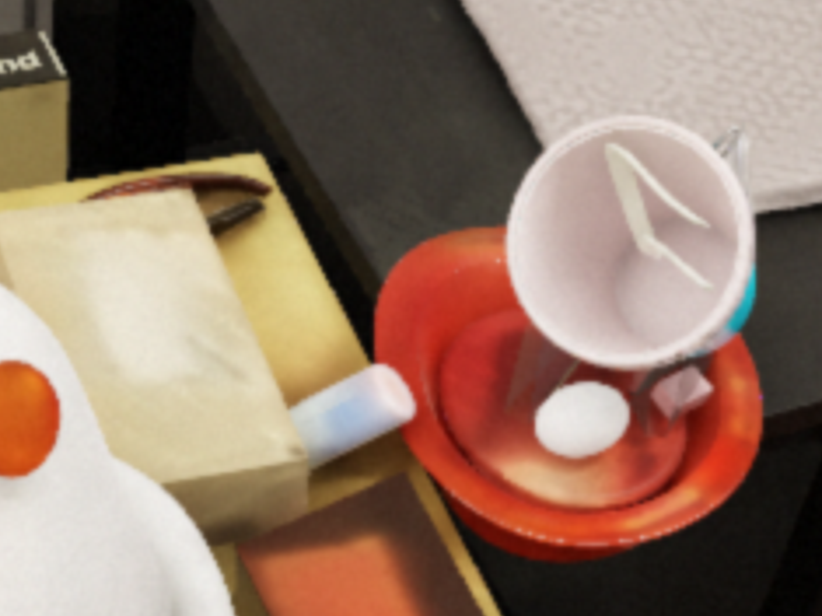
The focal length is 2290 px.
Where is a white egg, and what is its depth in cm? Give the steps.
Pixel: (606, 414)
Edge pixels: (535, 431), (629, 407)
Size in the image = sqrt((629 - 535)^2 + (431 - 407)^2) = 97 px
Physical size ≈ 4.1 cm
Depth = focal length * physical size / size in the image = 2290 * 4.1 / 97 = 96.8 cm
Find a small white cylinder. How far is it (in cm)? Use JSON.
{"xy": [369, 390], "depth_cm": 91.3}
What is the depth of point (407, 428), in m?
0.930
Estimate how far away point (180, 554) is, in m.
0.809
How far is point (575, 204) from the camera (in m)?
0.920
